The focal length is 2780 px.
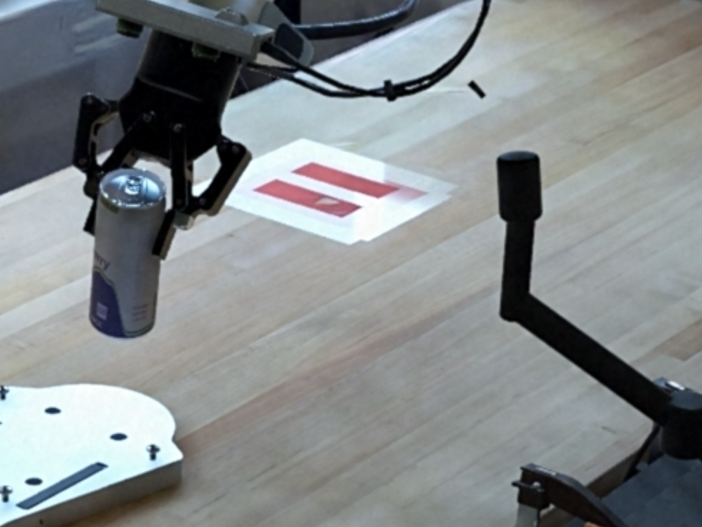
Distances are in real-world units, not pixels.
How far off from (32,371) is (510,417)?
0.41 metres

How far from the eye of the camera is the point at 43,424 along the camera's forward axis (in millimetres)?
2209

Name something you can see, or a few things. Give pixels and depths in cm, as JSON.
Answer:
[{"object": "flat red rectangle", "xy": [360, 204], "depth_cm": 271.8}, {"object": "can", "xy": [142, 208], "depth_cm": 211.0}]

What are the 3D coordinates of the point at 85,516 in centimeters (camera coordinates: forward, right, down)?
(211.5, -20.3, 19.3)

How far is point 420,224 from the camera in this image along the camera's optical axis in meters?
2.68

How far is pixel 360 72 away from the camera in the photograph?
3072 millimetres

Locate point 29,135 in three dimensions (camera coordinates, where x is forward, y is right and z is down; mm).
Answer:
(3523, -407, -162)

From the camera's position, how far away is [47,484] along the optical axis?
2117mm

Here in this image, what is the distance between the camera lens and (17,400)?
2.25 m

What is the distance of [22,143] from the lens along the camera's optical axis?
3516mm

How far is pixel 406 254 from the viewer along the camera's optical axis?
102.83 inches

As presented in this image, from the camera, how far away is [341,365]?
2.38 metres
